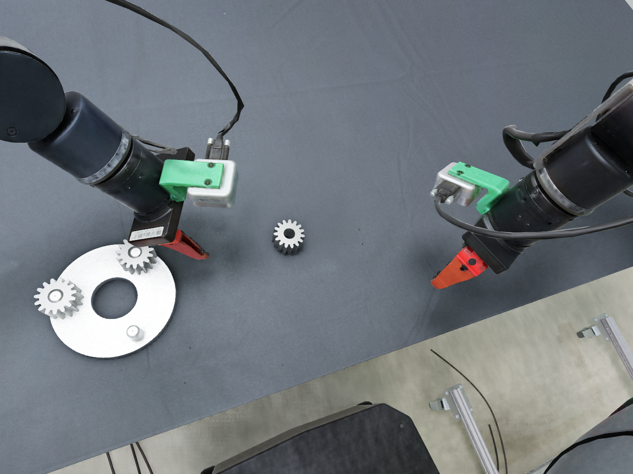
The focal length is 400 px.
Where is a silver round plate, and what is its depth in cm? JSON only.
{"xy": [144, 319], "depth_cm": 46.7}
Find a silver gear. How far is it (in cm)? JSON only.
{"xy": [282, 230], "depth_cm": 52.9}
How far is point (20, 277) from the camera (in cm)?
46.6
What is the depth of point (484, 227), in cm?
39.5
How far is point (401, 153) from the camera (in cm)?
65.4
